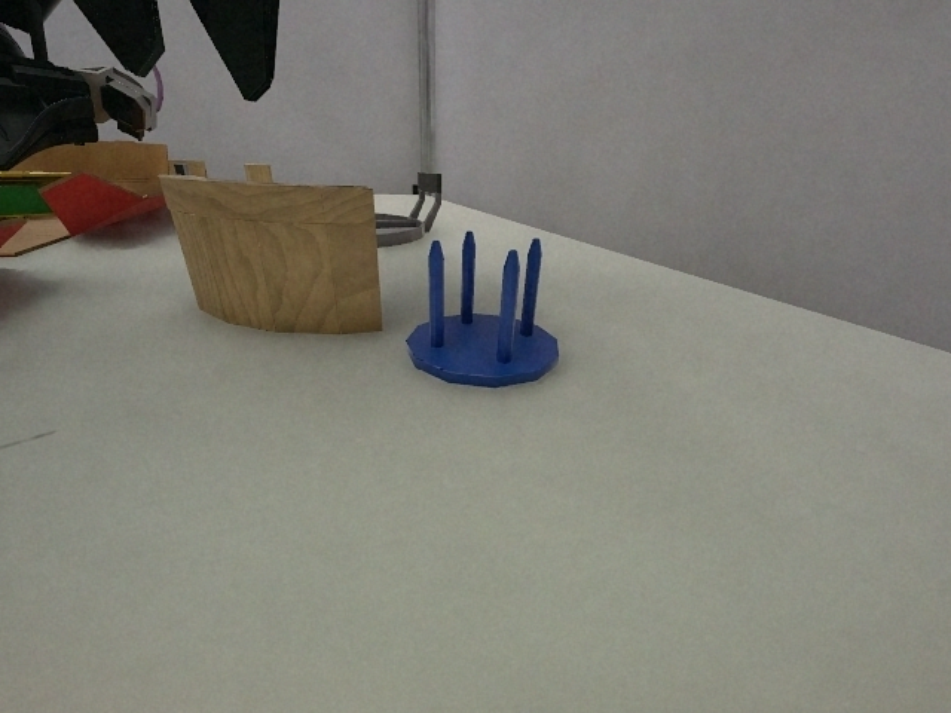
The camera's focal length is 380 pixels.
<question>How far into the scene is the pan, counting from the camera?</question>
<answer>36.6 centimeters</answer>
<question>Please work out how wide the toy at column 294, row 253 is.</question>
<answer>5.2 centimeters</answer>
